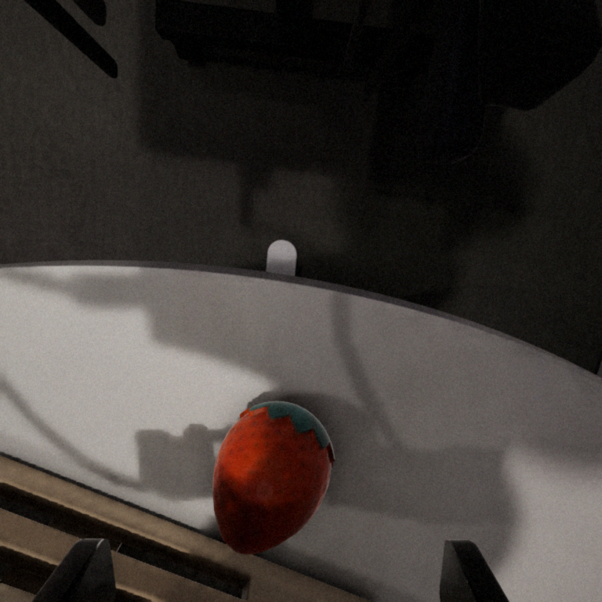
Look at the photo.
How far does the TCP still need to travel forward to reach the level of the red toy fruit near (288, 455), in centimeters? 1.2
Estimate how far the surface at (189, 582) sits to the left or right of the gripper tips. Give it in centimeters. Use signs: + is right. -3.9
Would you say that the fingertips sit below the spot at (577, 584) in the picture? no
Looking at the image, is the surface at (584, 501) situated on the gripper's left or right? right
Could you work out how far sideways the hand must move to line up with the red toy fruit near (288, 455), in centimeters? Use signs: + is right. 0.2
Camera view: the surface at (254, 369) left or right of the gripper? left
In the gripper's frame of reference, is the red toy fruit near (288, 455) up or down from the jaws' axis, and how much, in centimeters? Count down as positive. -1.3
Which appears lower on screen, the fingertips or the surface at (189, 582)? the surface at (189, 582)
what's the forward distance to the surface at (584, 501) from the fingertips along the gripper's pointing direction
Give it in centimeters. 4.6
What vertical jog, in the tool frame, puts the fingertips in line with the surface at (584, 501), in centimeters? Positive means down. 3.8
